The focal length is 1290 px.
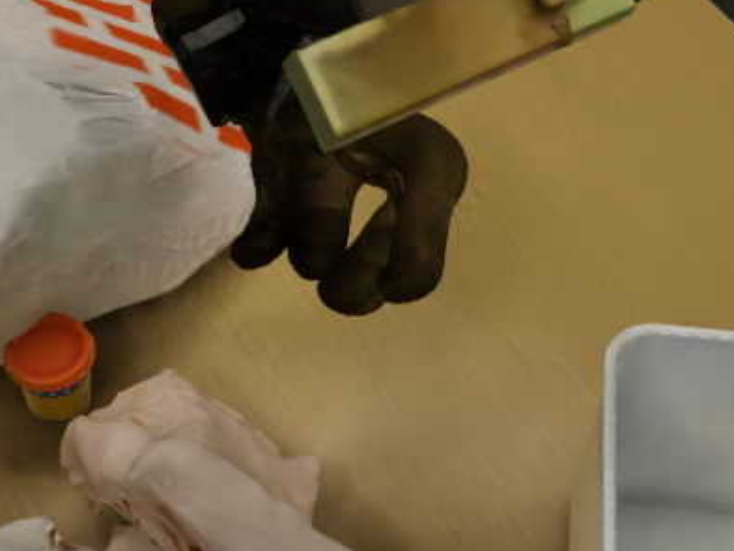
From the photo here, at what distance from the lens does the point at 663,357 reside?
642mm

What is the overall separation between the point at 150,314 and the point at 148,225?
8.1 cm

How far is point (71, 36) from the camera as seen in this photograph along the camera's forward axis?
2.522 feet

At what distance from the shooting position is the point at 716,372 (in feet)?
2.123

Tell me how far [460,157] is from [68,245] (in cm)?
23.9

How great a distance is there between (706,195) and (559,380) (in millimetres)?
187

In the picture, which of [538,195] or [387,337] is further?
[538,195]

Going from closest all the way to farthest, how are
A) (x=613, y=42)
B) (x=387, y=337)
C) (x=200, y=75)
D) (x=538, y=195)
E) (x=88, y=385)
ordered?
(x=200, y=75) < (x=88, y=385) < (x=387, y=337) < (x=538, y=195) < (x=613, y=42)

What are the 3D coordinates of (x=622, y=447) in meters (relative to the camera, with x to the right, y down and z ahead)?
(0.140, 0.094, 0.710)

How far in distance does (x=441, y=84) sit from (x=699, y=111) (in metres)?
0.509

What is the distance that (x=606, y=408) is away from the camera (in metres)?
0.601

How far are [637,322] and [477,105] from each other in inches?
8.11

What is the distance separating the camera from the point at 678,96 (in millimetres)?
941

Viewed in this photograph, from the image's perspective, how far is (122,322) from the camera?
0.811 metres

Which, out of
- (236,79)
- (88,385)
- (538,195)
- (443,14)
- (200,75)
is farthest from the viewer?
(538,195)

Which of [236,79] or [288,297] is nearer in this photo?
[236,79]

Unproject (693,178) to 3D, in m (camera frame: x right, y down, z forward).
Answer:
(0.224, -0.066, 0.896)

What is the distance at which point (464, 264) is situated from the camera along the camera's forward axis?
2.778 ft

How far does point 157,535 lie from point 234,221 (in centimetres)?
24.6

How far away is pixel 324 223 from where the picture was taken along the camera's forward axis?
1.932 feet

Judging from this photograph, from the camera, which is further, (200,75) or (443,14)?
(200,75)

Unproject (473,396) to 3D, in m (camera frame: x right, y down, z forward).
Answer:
(0.065, 0.074, 0.788)

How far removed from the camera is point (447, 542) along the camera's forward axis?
73.1 centimetres
